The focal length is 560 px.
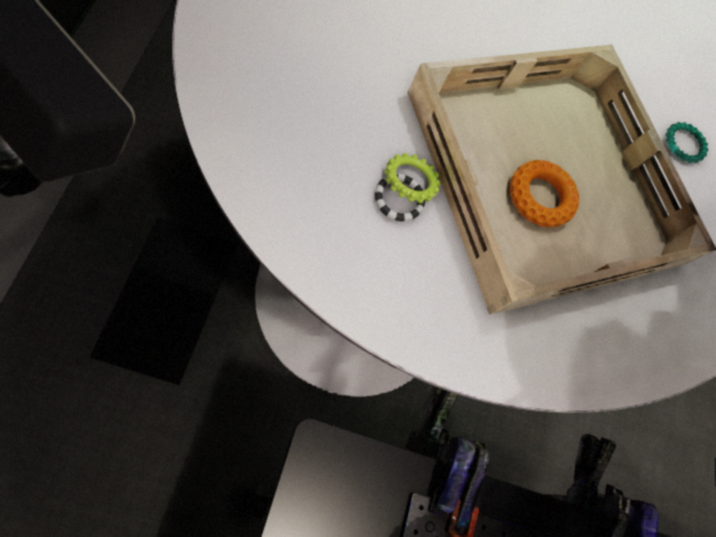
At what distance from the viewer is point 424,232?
645 mm

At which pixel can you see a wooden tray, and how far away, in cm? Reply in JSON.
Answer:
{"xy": [567, 113], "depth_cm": 75.2}

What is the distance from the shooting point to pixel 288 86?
26.54 inches

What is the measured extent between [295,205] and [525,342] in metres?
0.297

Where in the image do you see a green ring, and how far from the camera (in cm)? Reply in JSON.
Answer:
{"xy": [677, 152], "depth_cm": 76.2}

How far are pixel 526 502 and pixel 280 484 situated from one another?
29.2 cm

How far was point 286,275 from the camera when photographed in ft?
1.939

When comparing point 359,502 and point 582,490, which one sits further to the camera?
point 582,490

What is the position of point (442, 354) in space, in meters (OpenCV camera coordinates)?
(0.090, 0.091, 0.598)

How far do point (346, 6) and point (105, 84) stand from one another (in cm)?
60.8

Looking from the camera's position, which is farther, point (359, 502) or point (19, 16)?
point (359, 502)

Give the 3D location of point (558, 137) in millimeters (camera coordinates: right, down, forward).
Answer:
(263, -172, 735)

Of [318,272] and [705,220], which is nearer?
[318,272]

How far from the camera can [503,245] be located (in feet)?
2.160

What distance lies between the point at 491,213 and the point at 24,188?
502mm

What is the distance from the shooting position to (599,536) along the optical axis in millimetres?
672

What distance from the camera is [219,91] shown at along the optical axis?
65.1 cm

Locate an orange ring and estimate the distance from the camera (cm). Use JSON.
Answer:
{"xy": [554, 215], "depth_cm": 66.1}

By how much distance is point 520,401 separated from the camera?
599 mm

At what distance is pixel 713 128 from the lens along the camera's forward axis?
807mm
